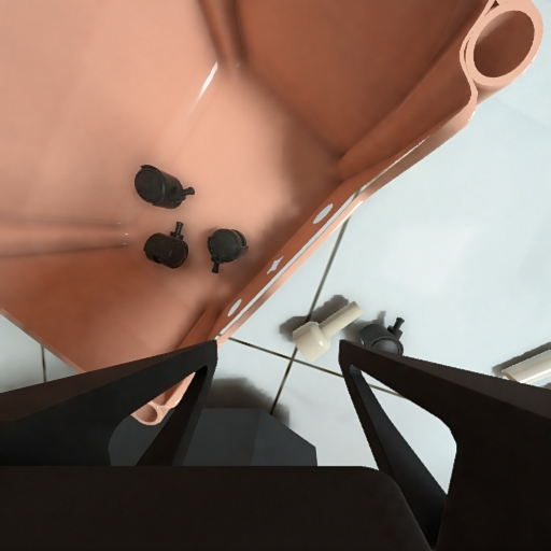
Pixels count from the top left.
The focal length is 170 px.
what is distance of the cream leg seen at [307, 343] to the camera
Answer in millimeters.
Around 195 millimeters
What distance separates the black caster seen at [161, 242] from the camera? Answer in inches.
Around 7.4 inches
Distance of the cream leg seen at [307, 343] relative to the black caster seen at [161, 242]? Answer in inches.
Around 7.8 inches
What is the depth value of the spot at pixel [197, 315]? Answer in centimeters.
Around 22.8 centimeters
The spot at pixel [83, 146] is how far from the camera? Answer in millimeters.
Around 148 millimeters
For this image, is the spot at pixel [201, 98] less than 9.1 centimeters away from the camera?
No
